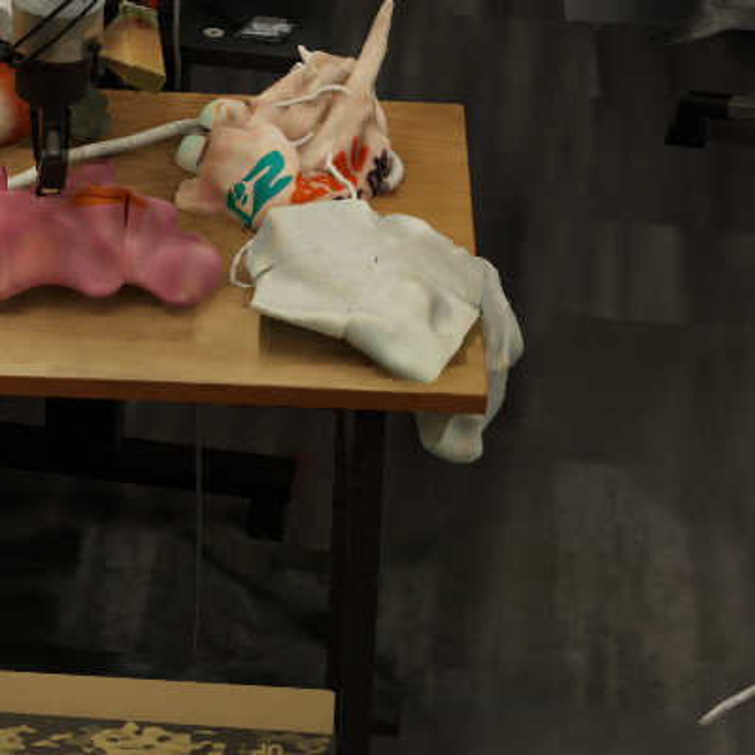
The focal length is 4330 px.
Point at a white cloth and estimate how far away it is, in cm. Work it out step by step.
Pixel: (344, 246)
Opposite edges: (273, 207), (503, 392)
Size in the image = √((503 − 273)² + (392 − 207)²) = 295 px
Physical size ≈ 28.6 cm
Distance from the camera = focal length × physical size ÷ size in the image = 4330 × 28.6 ÷ 295 = 419.8 cm
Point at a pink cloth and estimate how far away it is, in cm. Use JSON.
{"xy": [123, 225], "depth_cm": 414.8}
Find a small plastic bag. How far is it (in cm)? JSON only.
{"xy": [259, 25], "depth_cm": 462.8}
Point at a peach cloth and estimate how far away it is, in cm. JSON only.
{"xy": [251, 138], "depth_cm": 435.2}
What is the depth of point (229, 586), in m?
5.318
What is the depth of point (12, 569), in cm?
533.3
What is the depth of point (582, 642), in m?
5.238
